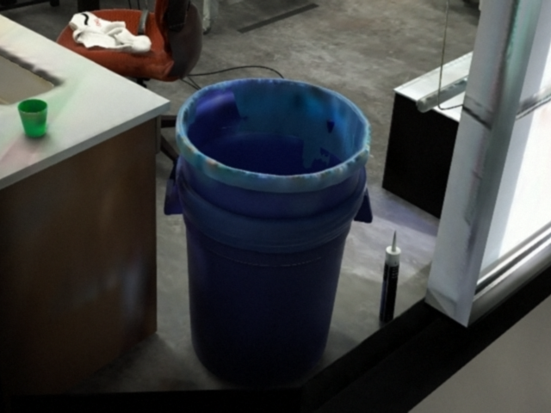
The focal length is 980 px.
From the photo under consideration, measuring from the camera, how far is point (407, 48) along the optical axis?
5.168 meters

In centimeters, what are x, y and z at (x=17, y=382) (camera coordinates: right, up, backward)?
(-74.2, -50.6, -282.0)

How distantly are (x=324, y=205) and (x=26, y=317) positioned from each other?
886mm

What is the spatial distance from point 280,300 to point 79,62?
92.7cm

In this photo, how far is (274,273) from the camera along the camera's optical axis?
2772 mm

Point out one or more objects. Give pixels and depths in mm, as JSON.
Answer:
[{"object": "white cloth", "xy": [88, 27], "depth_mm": 3881}, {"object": "green cup", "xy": [34, 123], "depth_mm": 2531}, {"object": "blue trash bin", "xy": [246, 142], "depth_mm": 3066}, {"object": "slim tube", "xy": [388, 295], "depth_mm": 3249}]

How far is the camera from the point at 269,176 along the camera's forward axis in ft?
8.349

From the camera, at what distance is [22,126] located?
260.2 cm

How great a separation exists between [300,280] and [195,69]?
2.247m

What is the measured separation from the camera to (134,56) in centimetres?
377.7

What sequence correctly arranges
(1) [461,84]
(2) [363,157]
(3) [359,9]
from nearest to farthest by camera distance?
(2) [363,157] < (1) [461,84] < (3) [359,9]

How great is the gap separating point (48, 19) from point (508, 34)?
318.9 cm

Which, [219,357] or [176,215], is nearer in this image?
[219,357]

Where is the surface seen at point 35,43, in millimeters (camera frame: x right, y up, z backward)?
(-736, 501, -3008)

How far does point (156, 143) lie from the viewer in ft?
9.326

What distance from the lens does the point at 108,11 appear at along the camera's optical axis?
4.117m

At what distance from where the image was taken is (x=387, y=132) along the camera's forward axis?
4439mm

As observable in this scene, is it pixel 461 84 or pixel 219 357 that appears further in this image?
pixel 219 357
